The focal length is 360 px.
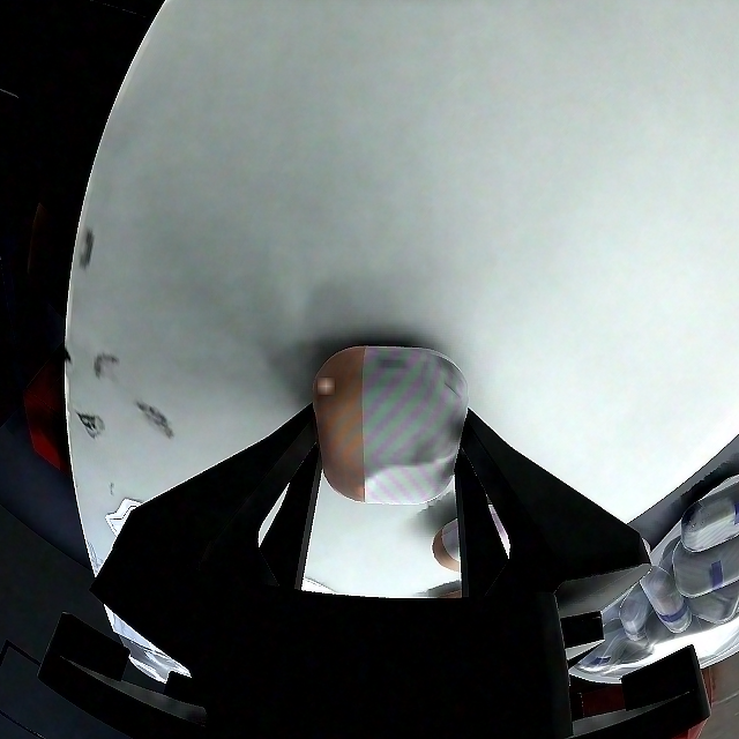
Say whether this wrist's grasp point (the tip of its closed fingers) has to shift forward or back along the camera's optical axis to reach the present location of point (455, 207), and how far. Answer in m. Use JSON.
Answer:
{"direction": "back", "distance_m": 0.036}

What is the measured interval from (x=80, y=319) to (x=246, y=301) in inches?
3.11

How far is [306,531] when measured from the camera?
99mm

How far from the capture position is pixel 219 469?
6.8 centimetres

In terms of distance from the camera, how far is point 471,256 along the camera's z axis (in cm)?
9.1

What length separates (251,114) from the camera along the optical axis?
0.239 feet

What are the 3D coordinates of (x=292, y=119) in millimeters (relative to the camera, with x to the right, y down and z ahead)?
(-19, -62, 74)

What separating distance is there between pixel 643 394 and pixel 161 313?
0.585 ft

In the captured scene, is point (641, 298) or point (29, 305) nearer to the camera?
point (641, 298)

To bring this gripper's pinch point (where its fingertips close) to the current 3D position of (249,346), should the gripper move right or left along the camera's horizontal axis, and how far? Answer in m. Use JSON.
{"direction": "left", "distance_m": 0.046}

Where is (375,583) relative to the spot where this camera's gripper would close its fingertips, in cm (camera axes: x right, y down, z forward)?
(-0.3, 12.4, 8.8)

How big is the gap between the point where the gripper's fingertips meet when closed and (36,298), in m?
1.571

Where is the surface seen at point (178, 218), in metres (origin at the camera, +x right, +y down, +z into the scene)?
(-0.056, -0.044, 0.089)

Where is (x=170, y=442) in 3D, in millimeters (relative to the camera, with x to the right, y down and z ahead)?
(-91, 33, 145)

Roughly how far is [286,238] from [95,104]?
2.410 ft

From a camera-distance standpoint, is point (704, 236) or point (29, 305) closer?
point (704, 236)

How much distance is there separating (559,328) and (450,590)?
197 millimetres

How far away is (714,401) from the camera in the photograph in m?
0.109

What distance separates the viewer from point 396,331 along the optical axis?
0.106 meters

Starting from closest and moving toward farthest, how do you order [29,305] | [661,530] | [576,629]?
[576,629] → [661,530] → [29,305]

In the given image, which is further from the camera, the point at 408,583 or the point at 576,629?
the point at 408,583

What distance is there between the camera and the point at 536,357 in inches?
4.19

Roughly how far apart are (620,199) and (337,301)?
0.088 metres

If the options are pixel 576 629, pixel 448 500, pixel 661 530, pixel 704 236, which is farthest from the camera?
pixel 661 530

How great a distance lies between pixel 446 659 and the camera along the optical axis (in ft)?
0.109

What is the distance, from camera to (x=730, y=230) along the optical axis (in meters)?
0.071

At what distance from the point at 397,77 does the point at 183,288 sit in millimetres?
87
